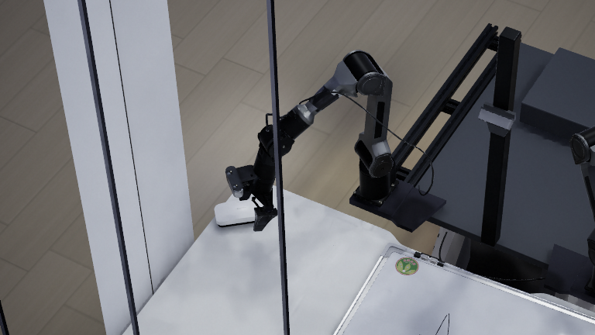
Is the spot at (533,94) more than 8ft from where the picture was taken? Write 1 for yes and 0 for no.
1
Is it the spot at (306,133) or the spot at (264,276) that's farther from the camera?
spot at (306,133)
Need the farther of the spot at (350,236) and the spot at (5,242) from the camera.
spot at (5,242)
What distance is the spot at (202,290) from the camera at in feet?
12.0
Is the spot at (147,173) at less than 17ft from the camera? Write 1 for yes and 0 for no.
1
